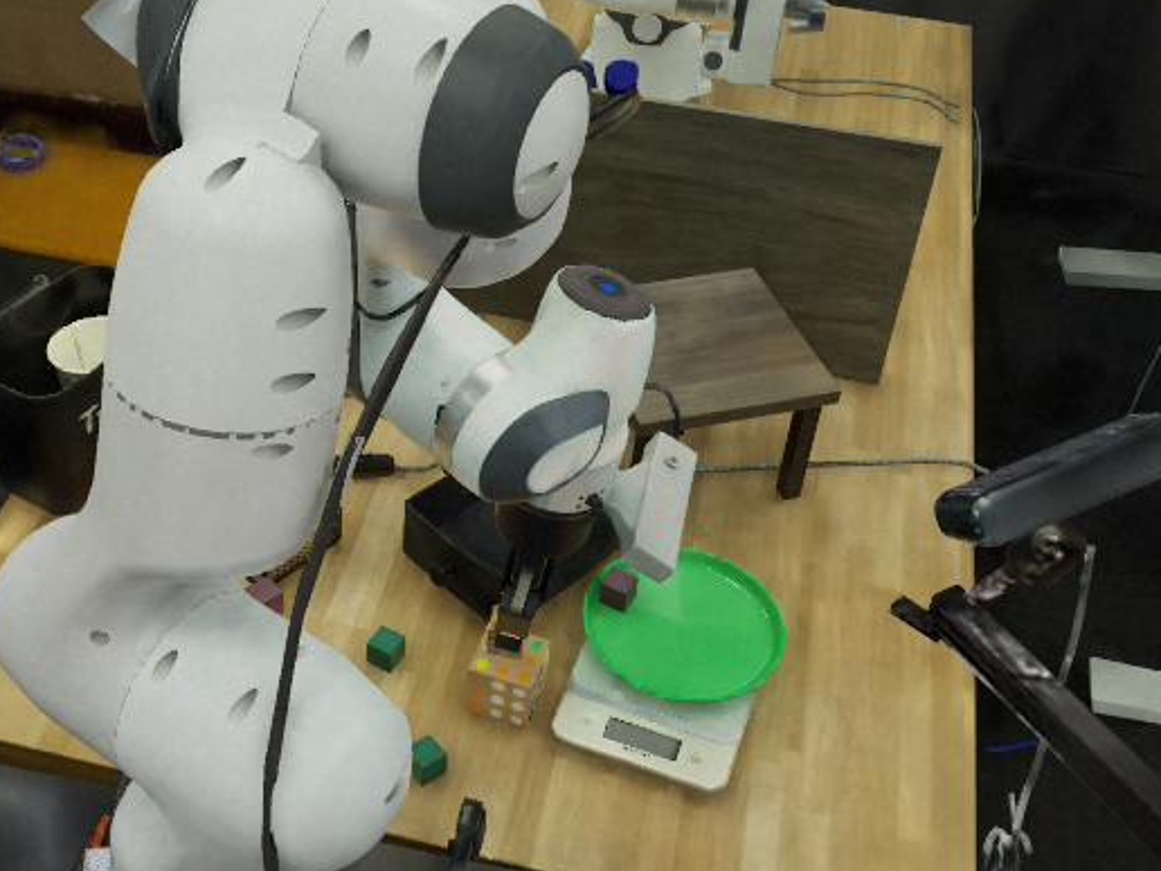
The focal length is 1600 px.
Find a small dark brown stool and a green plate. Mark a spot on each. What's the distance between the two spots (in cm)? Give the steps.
Small dark brown stool: at (712, 347), depth ≈ 152.3 cm
Green plate: at (709, 620), depth ≈ 141.2 cm
Gap in the image plane ≈ 24.3 cm
Depth gap = 152.3 - 141.2 = 11.1 cm
Total distance = sqrt(gap in the image plane^2 + depth gap^2) = sqrt(24.3^2 + 11.1^2) = 26.7 cm
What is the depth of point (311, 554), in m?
0.733
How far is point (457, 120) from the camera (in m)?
0.665
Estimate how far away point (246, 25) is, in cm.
70.1
